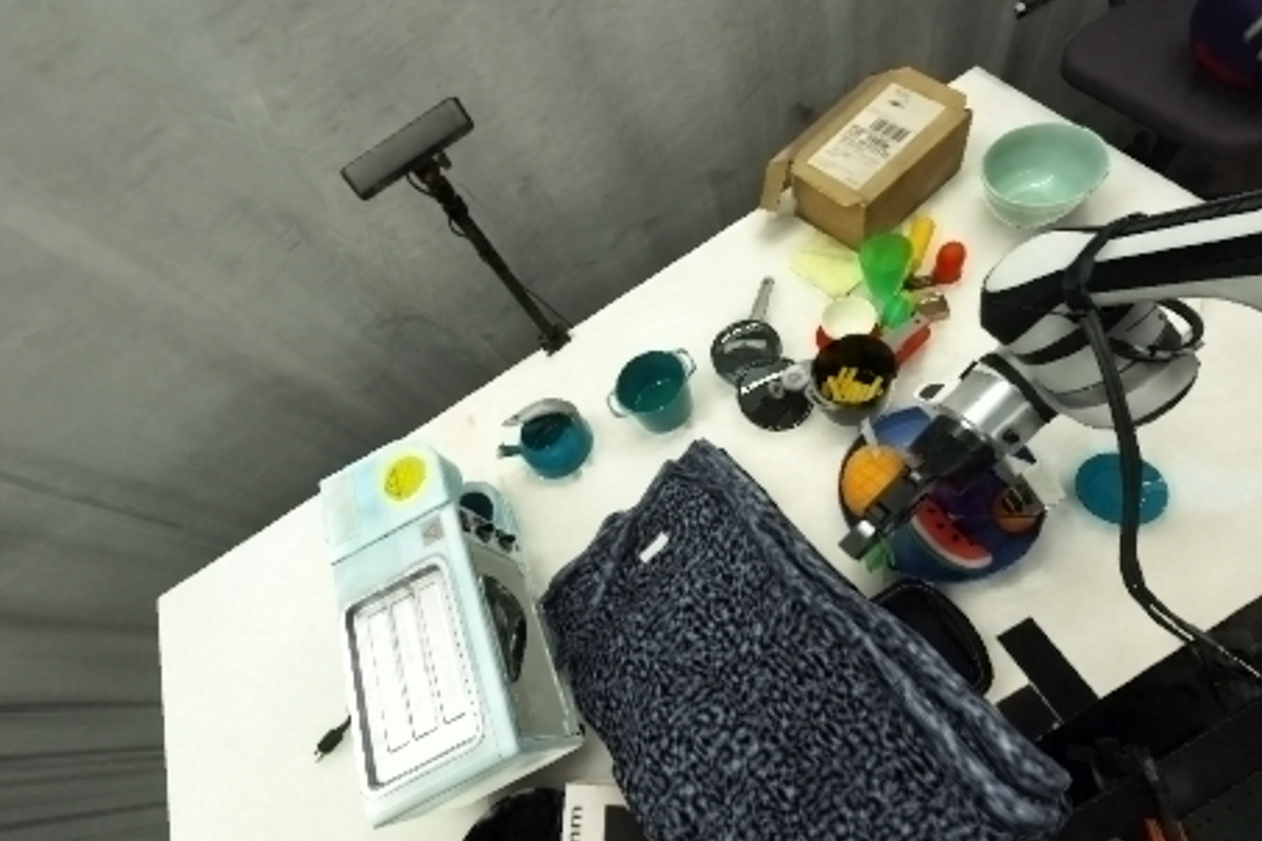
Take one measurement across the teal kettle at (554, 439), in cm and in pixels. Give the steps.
Physical span ≈ 14.3 cm
Edge pixels: (507, 418), (590, 455)
Apparent span = sqrt((590 - 507)^2 + (455 - 418)^2) = 91 px
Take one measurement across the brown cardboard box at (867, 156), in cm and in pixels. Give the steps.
Physical span ≈ 22.3 cm
Edge pixels: (828, 111), (915, 211)
Apparent span = sqrt((915 - 828)^2 + (211 - 111)^2) = 133 px
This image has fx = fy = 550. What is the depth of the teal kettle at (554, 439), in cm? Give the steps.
Depth = focal length * physical span / apparent span = 550 * 14.3 / 91 = 86.4 cm
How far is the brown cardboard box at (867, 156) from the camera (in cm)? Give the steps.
Depth = focal length * physical span / apparent span = 550 * 22.3 / 133 = 92.2 cm
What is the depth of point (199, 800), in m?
0.861
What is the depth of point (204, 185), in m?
0.793
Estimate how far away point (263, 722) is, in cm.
88.4
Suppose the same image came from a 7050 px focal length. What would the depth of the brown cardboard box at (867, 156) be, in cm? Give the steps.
Depth = focal length * physical span / apparent span = 7050 * 22.3 / 133 = 1182.1 cm
